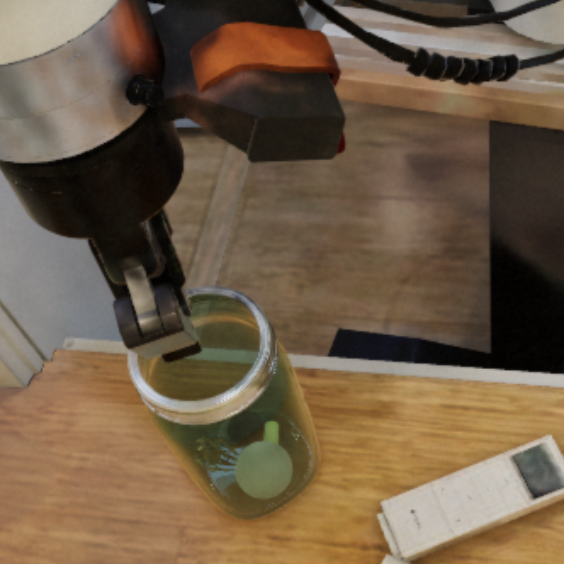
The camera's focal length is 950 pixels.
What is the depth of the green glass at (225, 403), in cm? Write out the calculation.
Real size ≈ 8.8 cm
Endpoints: (165, 438), (291, 366)
Size in pixels = sqrt((291 - 165)^2 + (438 - 366)^2) = 145 px
Distance from the camera = focal length * real size / size in pixels = 950 * 8.8 / 145 = 57.7 cm
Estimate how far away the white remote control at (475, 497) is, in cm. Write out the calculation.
Real size ≈ 4.4 cm
Endpoints: (464, 469), (489, 529)
Size in pixels = sqrt((489 - 464)^2 + (529 - 469)^2) = 65 px
Distance from the camera = focal length * real size / size in pixels = 950 * 4.4 / 65 = 64.3 cm
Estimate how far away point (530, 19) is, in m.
0.823
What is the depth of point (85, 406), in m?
0.738
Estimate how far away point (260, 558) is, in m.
0.656
